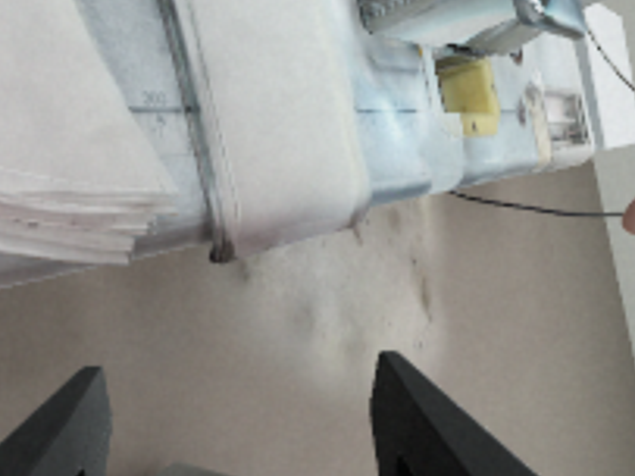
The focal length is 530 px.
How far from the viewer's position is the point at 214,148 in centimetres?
22.6

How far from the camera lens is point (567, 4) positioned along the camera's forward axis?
0.352 meters

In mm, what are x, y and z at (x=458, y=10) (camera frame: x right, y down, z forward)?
(86, -146, 352)

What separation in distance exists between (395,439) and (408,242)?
6.124ft

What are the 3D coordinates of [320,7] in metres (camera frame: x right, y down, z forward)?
(-0.001, -0.131, 0.300)

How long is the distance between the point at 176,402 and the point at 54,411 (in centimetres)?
110.3

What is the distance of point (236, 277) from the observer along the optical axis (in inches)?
49.64

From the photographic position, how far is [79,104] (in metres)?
0.178

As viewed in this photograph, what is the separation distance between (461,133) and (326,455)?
47.02 inches

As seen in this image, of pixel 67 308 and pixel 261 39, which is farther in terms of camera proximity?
pixel 67 308

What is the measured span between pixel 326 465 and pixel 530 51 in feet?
3.799

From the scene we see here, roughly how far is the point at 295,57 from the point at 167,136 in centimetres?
9.3

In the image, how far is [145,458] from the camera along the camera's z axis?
40.01 inches

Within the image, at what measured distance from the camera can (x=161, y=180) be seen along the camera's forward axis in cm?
20.5

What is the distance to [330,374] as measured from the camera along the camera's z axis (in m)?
1.495

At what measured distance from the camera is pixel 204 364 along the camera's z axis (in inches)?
45.56

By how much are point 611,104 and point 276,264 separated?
1196mm

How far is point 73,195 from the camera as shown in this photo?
17.4 cm

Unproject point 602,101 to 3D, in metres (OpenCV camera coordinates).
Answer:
(0.816, -0.408, 1.701)
